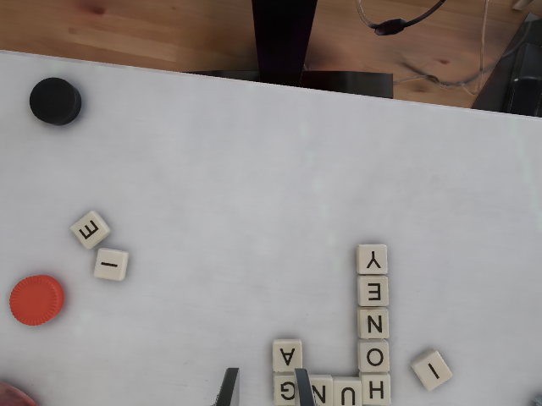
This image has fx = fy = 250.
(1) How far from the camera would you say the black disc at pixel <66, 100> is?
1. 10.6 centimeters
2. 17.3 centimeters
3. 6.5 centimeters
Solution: 2
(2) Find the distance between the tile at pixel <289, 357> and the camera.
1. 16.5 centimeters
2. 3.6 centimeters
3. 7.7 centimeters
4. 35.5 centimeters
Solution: 1
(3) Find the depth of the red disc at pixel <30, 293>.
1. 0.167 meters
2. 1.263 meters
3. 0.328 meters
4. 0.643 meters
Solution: 1
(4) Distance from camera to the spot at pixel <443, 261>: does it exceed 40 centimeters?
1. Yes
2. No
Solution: 2
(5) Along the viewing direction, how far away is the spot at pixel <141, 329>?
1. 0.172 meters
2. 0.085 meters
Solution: 1
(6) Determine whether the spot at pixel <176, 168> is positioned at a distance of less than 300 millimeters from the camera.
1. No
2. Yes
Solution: 2
